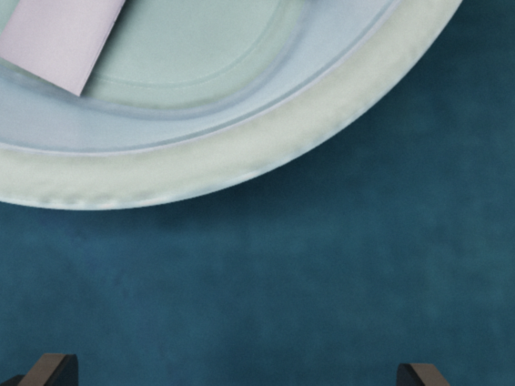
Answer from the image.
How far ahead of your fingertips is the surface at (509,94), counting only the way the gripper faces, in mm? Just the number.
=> 141
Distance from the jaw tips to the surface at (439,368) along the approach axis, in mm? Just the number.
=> 121
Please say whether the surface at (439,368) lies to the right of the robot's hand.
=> yep
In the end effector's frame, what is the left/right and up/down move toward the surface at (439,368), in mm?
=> 85 to the right, 41 down
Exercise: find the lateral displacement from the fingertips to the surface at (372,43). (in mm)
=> 38 to the right
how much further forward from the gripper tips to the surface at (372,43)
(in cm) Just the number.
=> 4.5
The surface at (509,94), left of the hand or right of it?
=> right
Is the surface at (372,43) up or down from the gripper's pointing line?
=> up
